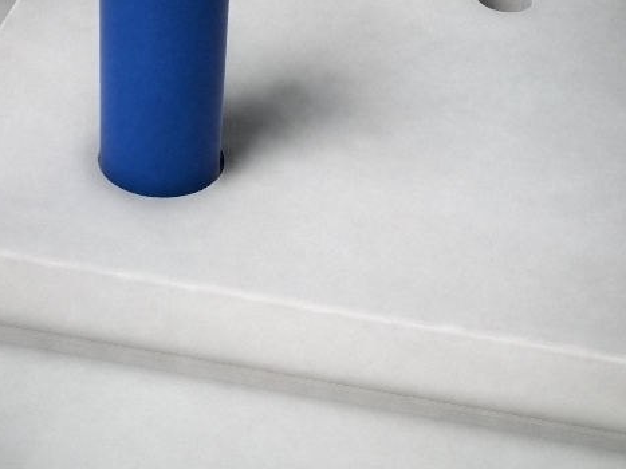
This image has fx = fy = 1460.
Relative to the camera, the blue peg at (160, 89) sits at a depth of 18.1 cm.
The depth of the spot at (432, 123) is 21.0 cm.
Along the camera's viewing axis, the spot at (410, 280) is 18.2 cm out.
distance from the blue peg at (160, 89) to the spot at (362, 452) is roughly 5.1 cm
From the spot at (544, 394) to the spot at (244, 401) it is 3.7 cm.
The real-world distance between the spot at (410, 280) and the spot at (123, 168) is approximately 4.0 cm.
